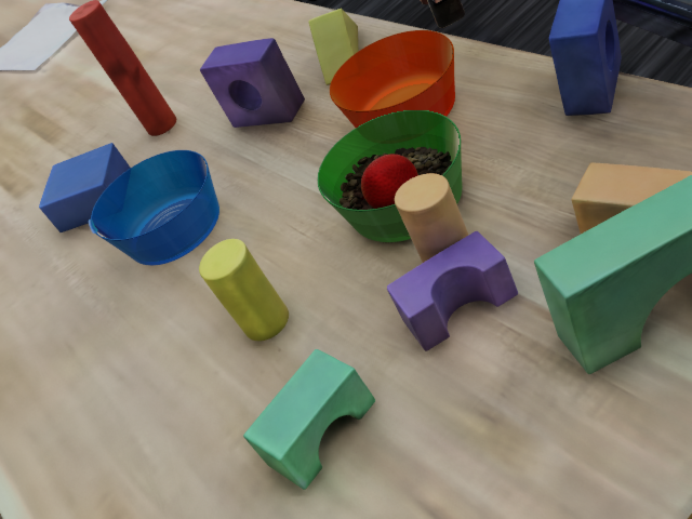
pixel column 223, row 173 to the long green block at pixel column 599, row 297 straight line ... 45.2 centimetres
the light orange cylinder block at pixel column 427, row 231 distance from lens ... 54.0 centimetres
3D dist the green bowl at pixel column 382, row 130 to the light orange cylinder block at pixel column 427, row 231 ... 16.4 centimetres
depth of pixel column 628, row 373 ... 47.5 centimetres
the blue bowl at pixel column 147, row 197 depth value ... 77.9 centimetres
